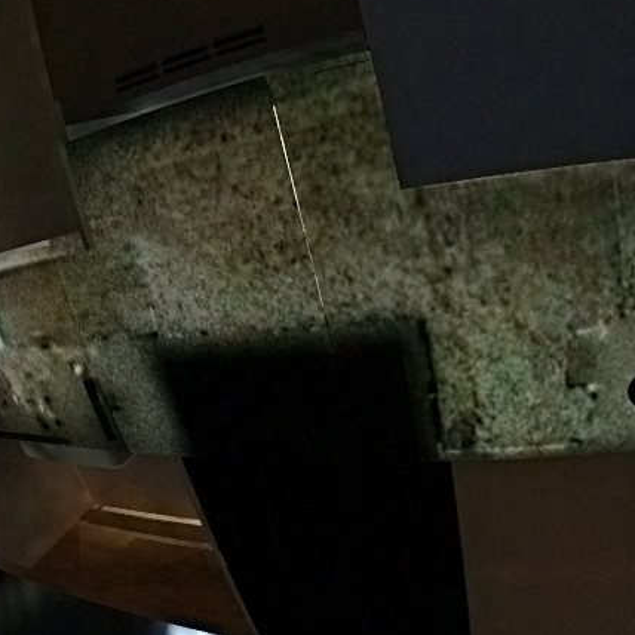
How far back from the surface at column 612, row 192 is the surface at column 245, row 264 along the optical axis? No need to be exact. Write numbers in words.
thirty-one centimetres

How much distance lies between the surface at column 407, row 344 and the surface at column 143, row 417, point to point? No need to be exact. Write numbers in words.
eighty centimetres

The surface at column 407, row 344: less than 88 centimetres from camera?
nope

I'd like to know which is nearer the camera: the surface at column 143, row 417 or the surface at column 101, row 54.
the surface at column 101, row 54

What's nearer the camera in this picture, the surface at column 54, row 76 or the surface at column 137, row 346?
the surface at column 54, row 76

The surface at column 101, row 54 and the surface at column 245, row 264: distance? No need to be exact. Write numbers in words.
fifty-nine centimetres

